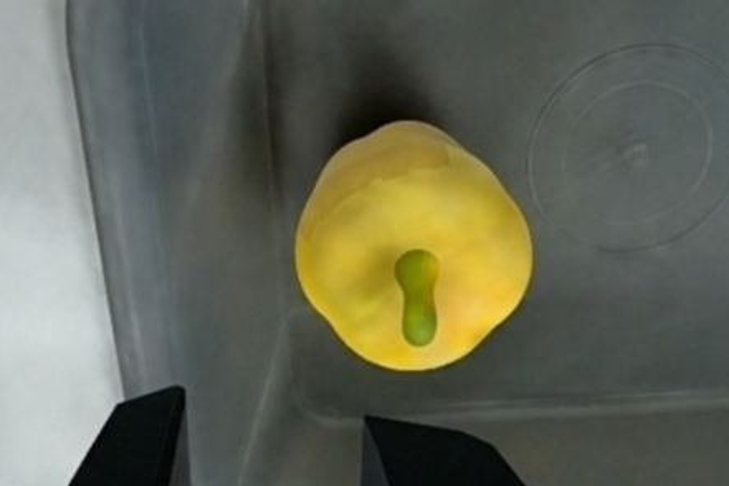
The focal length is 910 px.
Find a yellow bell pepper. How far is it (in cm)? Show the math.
Position in the image: (428, 247)
Endpoints: (328, 162), (489, 331)
Span in the image = √((489 - 328)² + (331 - 162)²) = 233 px
Physical span ≈ 5.1 cm
Distance from the camera = focal length × physical span / span in the image = 910 × 5.1 / 233 = 19.9 cm
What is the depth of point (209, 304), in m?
0.200
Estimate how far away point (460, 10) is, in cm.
22.1
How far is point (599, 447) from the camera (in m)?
0.250
